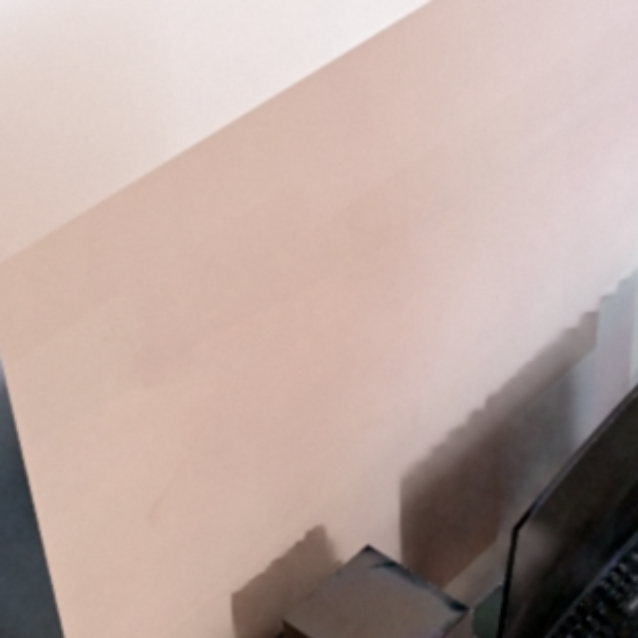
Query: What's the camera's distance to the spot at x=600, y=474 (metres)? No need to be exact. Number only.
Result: 2.0
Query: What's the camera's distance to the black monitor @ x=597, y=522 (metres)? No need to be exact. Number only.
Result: 2.0
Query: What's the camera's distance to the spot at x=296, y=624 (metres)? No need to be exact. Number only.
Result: 1.7
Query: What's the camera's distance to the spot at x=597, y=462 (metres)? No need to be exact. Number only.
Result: 1.9
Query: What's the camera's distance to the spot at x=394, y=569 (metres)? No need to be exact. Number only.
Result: 1.8
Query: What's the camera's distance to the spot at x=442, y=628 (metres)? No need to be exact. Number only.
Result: 1.7
